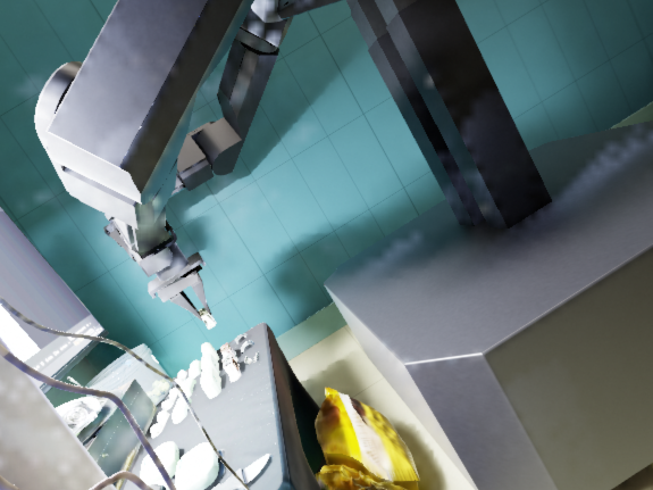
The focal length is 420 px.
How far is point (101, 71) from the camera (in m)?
0.345
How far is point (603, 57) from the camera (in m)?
1.285
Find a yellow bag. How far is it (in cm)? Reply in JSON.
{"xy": [378, 457], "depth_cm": 55.4}
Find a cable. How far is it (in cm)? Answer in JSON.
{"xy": [190, 407], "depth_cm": 29.6}
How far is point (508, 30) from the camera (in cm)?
124.4
